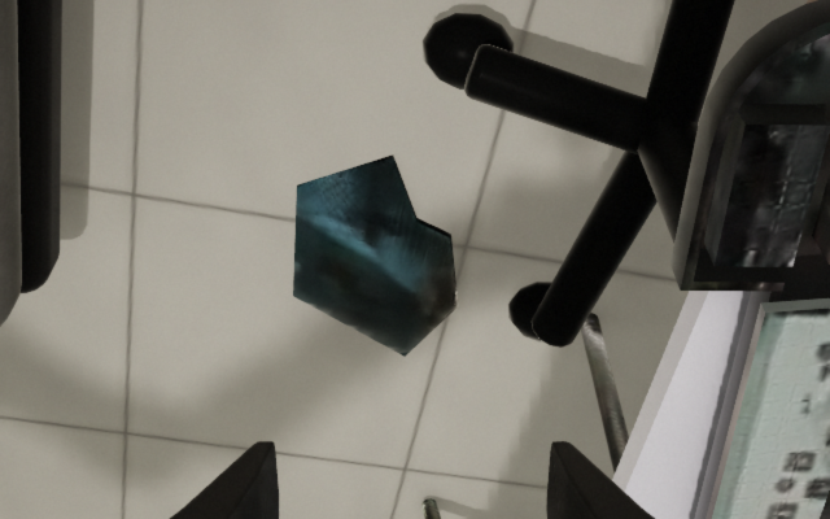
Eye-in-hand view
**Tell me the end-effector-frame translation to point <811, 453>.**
Right: 0.137 metres, down: 0.109 metres, forward: 0.140 metres.

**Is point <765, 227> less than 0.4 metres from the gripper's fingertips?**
Yes.

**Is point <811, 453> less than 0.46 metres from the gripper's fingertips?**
Yes.

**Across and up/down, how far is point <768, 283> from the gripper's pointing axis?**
Right: 0.112 metres, down: 0.044 metres.

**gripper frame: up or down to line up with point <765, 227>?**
Down.

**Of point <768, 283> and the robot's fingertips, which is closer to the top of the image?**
Point <768, 283>.

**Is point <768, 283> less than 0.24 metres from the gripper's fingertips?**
Yes.

